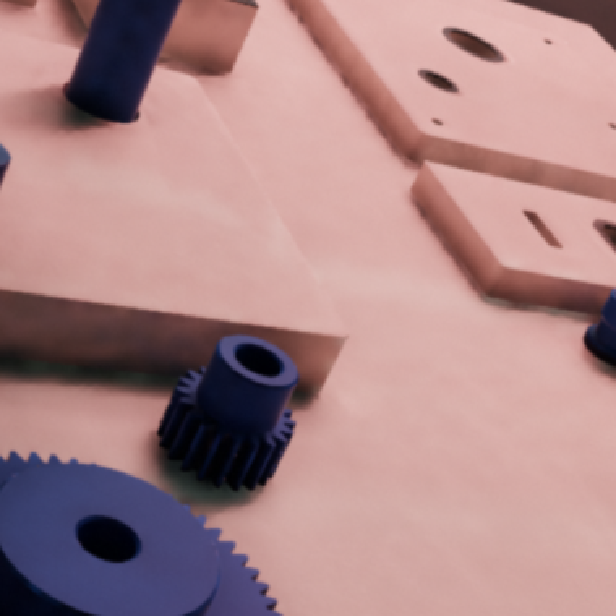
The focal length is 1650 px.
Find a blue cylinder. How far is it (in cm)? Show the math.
Pixel: (130, 38)
Endpoints: (93, 17), (163, 43)
Size in pixels = √((163 − 93)² + (43 − 17)²) = 75 px
Actual size ≈ 1.5 cm
Distance from the camera = focal length × actual size / size in pixels = 1650 × 1.5 / 75 = 33.0 cm
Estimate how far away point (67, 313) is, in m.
0.288
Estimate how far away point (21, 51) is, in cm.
36.2
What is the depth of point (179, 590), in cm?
22.4
